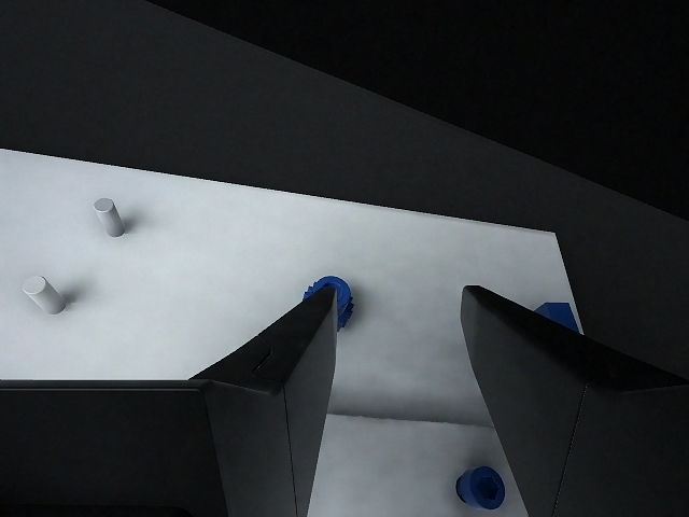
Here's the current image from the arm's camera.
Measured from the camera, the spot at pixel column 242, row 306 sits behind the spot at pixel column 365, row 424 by 2.9 cm.
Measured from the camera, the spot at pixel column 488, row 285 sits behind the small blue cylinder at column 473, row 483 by 7.7 cm.
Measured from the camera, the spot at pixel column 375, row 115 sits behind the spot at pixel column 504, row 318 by 19.0 cm.
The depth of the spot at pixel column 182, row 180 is 20.8 cm.
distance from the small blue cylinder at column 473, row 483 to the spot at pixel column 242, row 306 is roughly 11.1 cm
